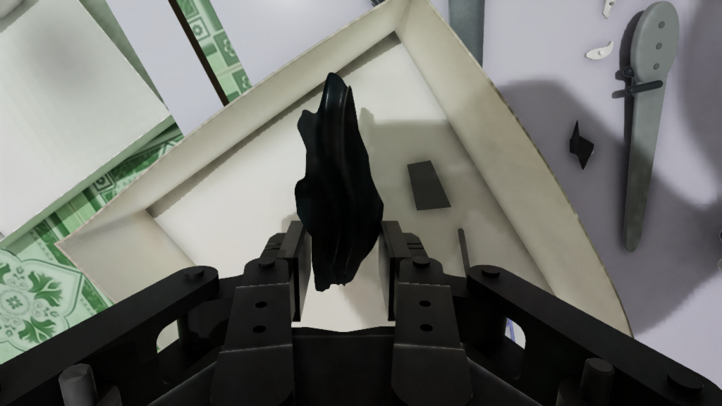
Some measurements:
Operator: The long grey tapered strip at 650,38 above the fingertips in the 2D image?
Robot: Yes
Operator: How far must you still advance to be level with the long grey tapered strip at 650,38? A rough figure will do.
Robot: 4 in
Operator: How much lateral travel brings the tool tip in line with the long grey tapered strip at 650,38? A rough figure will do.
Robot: Right 7 in
